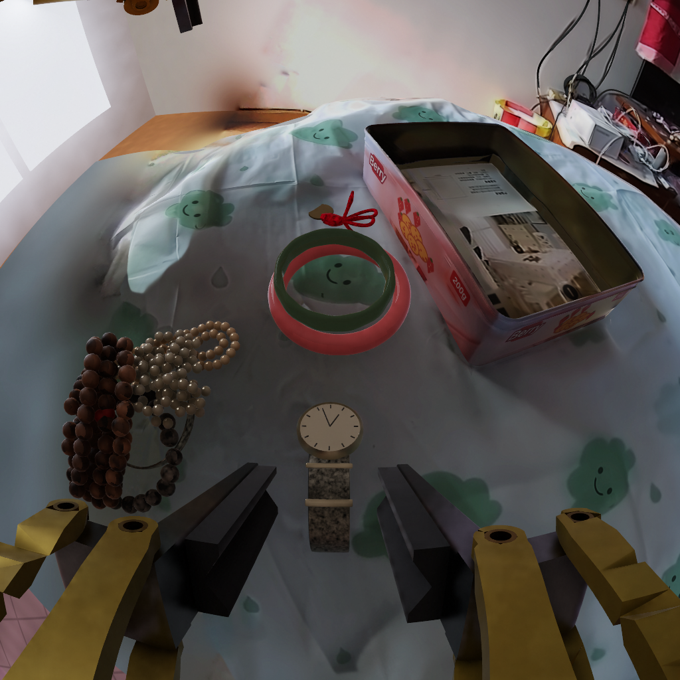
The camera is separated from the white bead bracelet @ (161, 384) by 0.144 m.
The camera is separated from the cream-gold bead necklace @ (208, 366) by 0.179 m.
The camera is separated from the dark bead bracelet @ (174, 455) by 0.142 m.
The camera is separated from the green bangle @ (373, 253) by 0.200 m.
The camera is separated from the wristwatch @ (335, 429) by 0.132 m.
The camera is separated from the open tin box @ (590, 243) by 0.210 m.
